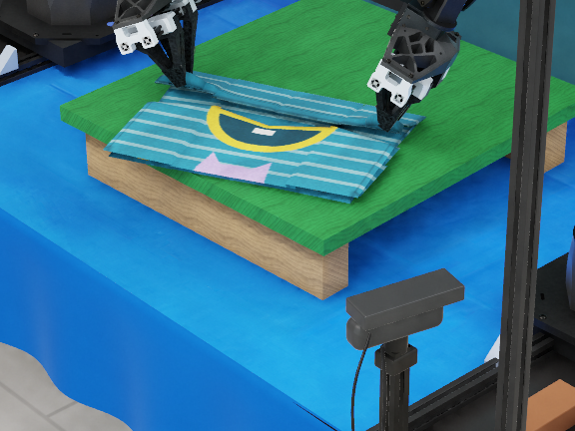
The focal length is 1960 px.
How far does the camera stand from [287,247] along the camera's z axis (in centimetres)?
211.4

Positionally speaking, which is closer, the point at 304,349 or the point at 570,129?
the point at 304,349

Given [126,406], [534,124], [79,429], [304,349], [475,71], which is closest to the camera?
[534,124]

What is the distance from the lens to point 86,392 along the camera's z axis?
224.1cm

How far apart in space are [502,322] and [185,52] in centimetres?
75.2

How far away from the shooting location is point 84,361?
222.3 centimetres

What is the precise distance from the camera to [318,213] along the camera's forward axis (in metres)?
2.080

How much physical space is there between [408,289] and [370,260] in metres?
0.428

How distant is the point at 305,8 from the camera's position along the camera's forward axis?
2515 mm

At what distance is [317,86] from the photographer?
2329 mm

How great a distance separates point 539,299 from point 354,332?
36.5 centimetres

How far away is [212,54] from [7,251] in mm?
357

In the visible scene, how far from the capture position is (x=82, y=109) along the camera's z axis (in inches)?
89.92

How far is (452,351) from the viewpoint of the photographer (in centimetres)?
202.6

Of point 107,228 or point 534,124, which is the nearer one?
point 534,124

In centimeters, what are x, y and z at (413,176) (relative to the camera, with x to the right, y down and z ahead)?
(13.8, -4.3, 214.5)

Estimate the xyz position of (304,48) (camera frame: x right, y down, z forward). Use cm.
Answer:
(2.2, -20.7, 241.6)

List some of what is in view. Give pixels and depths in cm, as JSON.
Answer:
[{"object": "small triangular wedge", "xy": [4, 59], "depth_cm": 253.0}]
